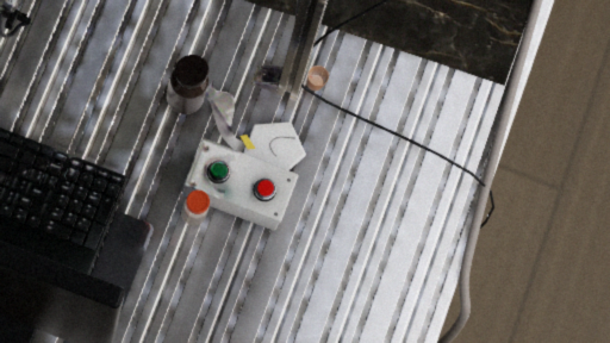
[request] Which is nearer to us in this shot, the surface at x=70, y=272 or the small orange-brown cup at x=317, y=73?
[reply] the surface at x=70, y=272
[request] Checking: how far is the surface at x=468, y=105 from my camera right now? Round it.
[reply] 268 centimeters
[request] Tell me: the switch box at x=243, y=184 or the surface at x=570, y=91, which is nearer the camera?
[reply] the switch box at x=243, y=184
